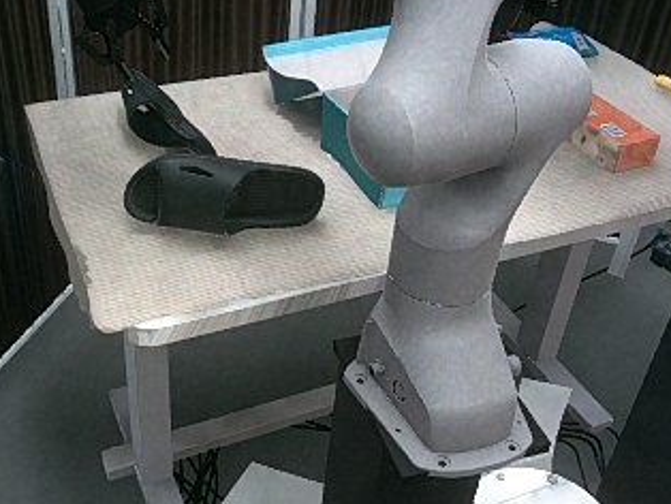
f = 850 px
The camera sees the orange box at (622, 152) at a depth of 136.6cm.
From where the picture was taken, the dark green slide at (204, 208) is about 110.6cm away.
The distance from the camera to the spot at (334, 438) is 111.1cm.
